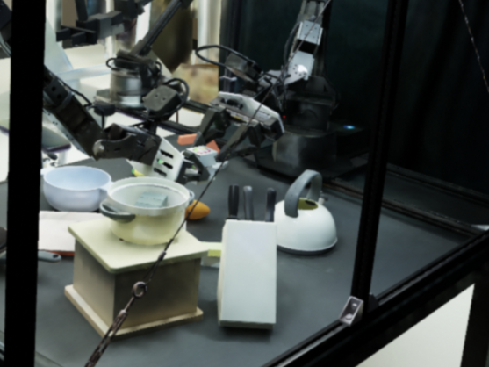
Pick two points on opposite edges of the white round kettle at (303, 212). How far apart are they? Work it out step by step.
Physical size ~ 13.3 cm
Edges: (300, 175), (308, 256)
Apparent size = sqrt((308 - 300)**2 + (256 - 175)**2) = 81 px
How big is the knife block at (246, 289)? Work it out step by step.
Physical size ~ 14.6 cm
Edges: (245, 327), (248, 221)
Apparent size = sqrt((248 - 245)**2 + (327 - 221)**2) = 106 px
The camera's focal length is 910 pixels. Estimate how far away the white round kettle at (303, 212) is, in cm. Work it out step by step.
Distance from the camera = focal length * physical size / apparent size = 910 * 13.3 / 81 = 149.4 cm
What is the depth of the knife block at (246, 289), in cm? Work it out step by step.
Distance from the camera = focal length * physical size / apparent size = 910 * 14.6 / 106 = 125.3 cm
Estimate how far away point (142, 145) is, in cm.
141.3
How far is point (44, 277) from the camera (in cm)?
137.4
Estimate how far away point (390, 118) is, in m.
1.221
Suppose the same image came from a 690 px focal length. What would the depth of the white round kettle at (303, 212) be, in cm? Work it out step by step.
Distance from the camera = focal length * physical size / apparent size = 690 * 13.3 / 81 = 113.3 cm
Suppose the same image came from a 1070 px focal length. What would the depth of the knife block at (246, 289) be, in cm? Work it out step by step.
Distance from the camera = focal length * physical size / apparent size = 1070 * 14.6 / 106 = 147.4 cm
